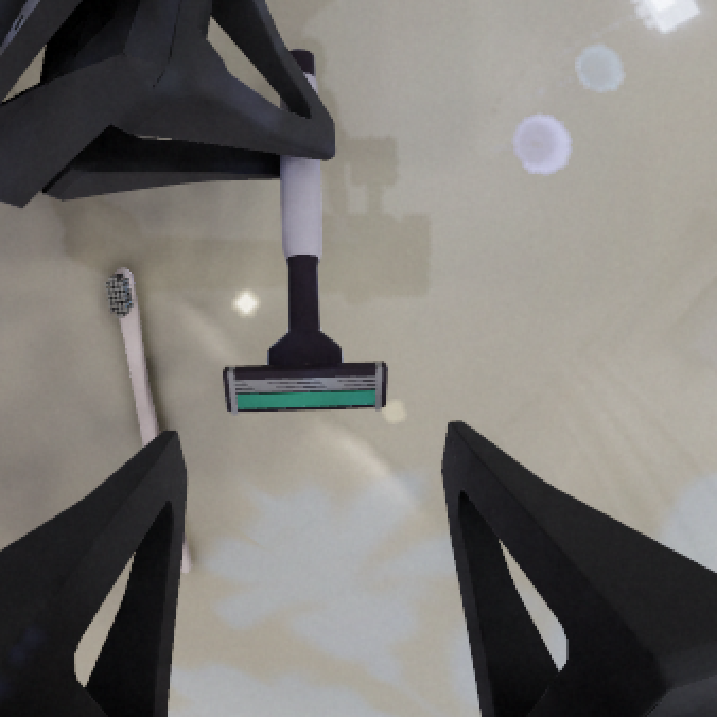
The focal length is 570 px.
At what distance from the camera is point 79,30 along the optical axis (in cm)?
12.0

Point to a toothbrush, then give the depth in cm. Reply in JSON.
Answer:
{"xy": [119, 306], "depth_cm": 24.6}

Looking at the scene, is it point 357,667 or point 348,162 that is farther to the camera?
point 357,667

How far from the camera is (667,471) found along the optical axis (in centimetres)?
28.5

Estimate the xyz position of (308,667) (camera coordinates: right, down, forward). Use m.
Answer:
(-0.030, 0.205, 0.340)

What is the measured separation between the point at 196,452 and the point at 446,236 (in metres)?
0.166

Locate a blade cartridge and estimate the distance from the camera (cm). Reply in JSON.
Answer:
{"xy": [289, 385], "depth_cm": 13.3}

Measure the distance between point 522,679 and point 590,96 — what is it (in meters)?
0.232

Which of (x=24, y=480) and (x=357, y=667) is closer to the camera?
(x=24, y=480)

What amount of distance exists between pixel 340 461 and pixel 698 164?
232 millimetres

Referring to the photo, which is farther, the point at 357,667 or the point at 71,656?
the point at 357,667

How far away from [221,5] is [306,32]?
0.339 feet

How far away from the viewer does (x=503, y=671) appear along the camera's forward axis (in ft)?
0.293

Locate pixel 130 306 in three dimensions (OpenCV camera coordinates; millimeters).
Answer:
(-106, -24, 251)

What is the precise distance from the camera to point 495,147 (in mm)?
233

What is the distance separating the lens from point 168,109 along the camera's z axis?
99mm

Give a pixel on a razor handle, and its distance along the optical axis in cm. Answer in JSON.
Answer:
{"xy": [295, 179], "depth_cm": 15.8}

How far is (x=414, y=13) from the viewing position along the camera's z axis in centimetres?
21.5

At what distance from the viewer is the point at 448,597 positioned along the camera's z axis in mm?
316

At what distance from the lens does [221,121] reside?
0.373ft
